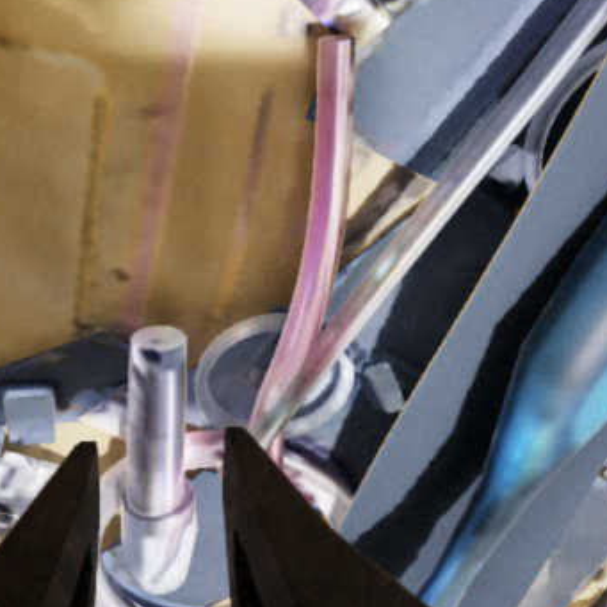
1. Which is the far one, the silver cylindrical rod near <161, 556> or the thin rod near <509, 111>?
silver cylindrical rod
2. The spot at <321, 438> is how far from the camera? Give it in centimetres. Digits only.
14.6
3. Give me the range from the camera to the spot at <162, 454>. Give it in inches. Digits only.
4.9
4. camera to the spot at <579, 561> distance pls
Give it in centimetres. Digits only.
18.1
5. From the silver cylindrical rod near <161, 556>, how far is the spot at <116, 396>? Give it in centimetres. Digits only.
3.1
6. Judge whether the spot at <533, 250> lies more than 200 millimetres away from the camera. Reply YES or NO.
NO
